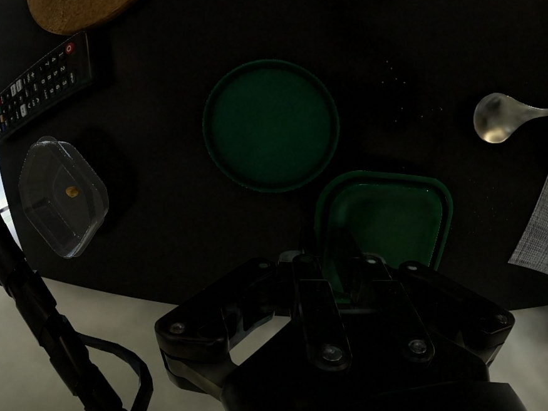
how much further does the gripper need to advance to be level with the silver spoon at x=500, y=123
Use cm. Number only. 1.2
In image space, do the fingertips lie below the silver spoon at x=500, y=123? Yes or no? Yes.
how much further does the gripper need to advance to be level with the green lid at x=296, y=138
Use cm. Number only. 3.1
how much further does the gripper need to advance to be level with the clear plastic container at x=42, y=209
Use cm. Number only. 4.9
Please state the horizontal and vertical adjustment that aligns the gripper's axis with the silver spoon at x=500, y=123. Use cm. right by 12.7 / up by 8.1
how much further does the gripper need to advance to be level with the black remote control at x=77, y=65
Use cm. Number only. 3.3
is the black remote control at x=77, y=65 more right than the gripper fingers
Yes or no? No.
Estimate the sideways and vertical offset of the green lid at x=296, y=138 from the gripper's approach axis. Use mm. left by 15 / up by 57
